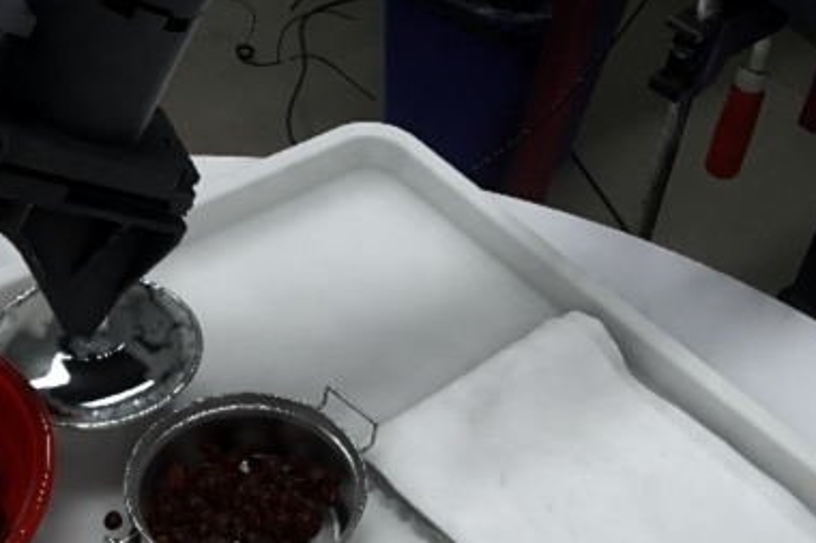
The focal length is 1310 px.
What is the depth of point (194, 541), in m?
0.54
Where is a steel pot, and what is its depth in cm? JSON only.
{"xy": [239, 413], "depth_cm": 57.2}
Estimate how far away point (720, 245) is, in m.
1.96
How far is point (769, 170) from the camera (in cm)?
211.3
